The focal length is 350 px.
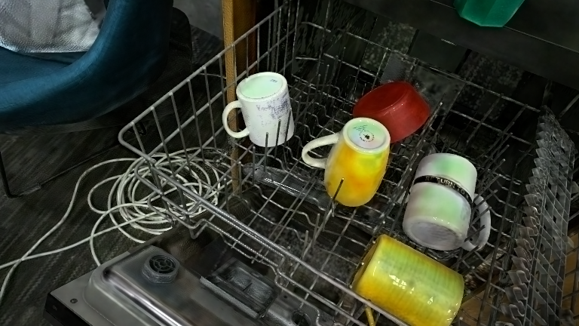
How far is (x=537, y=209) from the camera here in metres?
0.419

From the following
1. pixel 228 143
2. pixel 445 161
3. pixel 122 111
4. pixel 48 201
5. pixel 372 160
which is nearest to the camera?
pixel 372 160

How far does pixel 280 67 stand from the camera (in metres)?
0.720

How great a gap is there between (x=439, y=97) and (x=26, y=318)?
3.775 ft

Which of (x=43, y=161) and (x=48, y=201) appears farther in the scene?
(x=43, y=161)

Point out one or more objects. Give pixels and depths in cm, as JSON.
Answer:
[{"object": "dishwasher wire rack", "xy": [405, 66], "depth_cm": 62.5}, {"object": "yellow mug", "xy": [365, 143], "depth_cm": 46.0}]

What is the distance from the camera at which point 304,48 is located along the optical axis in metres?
0.777

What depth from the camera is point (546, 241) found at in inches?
15.87

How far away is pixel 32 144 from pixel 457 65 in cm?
147.0

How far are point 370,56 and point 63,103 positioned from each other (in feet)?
2.951

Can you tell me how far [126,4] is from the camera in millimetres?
676

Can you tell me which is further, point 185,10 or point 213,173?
point 185,10

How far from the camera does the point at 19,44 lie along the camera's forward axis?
91.7 cm

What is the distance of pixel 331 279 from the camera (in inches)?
13.00

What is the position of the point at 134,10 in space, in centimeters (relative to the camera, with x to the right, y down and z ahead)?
(-30.5, -30.1, 69.8)

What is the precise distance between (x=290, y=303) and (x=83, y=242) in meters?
0.823

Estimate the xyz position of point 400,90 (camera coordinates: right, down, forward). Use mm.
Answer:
(168, -109, 535)

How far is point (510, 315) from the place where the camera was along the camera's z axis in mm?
332
